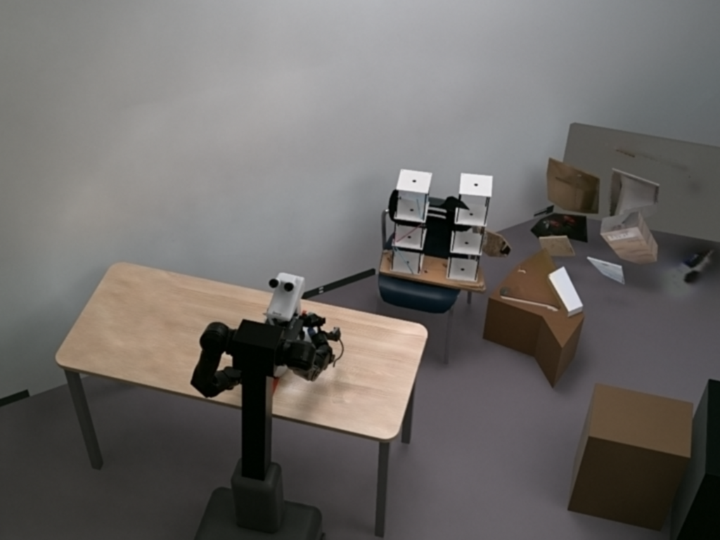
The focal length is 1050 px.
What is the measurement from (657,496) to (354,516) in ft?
4.195

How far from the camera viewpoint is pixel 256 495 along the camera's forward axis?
4.035 meters

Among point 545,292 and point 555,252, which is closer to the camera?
point 545,292

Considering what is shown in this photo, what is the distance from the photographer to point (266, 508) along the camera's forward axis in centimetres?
408.6

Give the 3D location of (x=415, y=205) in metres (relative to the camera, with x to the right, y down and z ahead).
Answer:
(0.256, -0.295, 4.833)

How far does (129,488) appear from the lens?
4.633 metres

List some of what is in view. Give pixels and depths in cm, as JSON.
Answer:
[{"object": "chair", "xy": [426, 294], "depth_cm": 491.3}]

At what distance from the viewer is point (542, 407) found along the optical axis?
498.4 cm

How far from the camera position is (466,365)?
5.159 m

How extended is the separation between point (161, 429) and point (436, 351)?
4.545 ft

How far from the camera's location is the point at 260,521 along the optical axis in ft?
13.658

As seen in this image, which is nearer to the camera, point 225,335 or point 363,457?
point 225,335

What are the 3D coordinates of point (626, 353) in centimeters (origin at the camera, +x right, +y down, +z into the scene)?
(132.1, 41.4, 523.0)

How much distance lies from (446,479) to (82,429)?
5.256ft

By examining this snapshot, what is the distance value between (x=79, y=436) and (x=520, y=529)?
79.91 inches

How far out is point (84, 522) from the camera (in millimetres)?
4509

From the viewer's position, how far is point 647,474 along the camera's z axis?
427.2 centimetres

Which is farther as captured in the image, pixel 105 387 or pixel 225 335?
pixel 105 387
